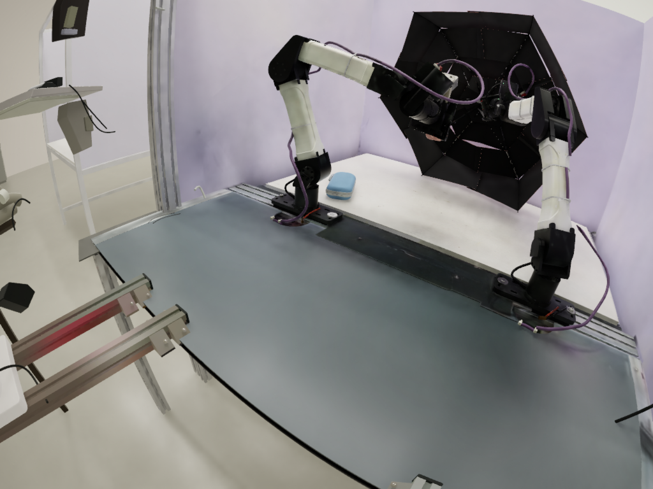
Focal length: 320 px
Ranking pixel (191, 218) and pixel (467, 411) by distance from the camera, which comes out farther? Tell me briefly.
=> Pixel (191, 218) is further.
Where along the depth axis is pixel (386, 264), counting from the camera? Tell me briefly.
=> It's about 649 mm away.
Looking at this photo, what's the depth of pixel (106, 269)? Tell me briefly.
=> Roughly 666 mm.
